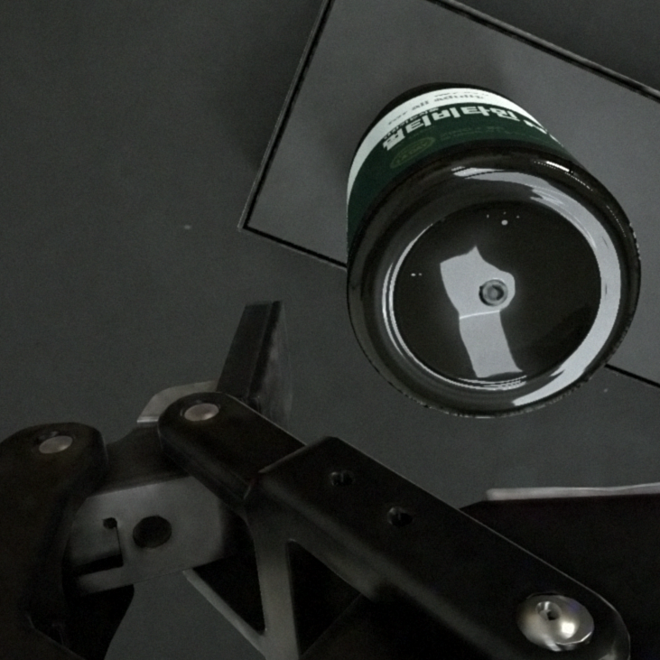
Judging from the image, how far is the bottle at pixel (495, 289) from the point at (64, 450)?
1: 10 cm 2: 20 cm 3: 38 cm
1: 10 cm
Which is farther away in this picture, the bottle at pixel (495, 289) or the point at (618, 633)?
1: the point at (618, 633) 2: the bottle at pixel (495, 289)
2: the bottle at pixel (495, 289)
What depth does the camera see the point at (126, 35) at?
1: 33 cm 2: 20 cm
1: 33 cm
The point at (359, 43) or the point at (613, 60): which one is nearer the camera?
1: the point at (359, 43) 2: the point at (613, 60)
1: the point at (359, 43)
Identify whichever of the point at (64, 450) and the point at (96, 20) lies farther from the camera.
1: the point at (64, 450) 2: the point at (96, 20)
2: the point at (96, 20)
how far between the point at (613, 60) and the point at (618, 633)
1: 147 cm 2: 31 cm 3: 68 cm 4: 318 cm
2: 31 cm
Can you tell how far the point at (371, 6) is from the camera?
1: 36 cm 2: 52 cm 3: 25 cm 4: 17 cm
3: 25 cm
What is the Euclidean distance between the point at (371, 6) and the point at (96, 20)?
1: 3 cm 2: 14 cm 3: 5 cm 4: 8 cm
2: 14 cm
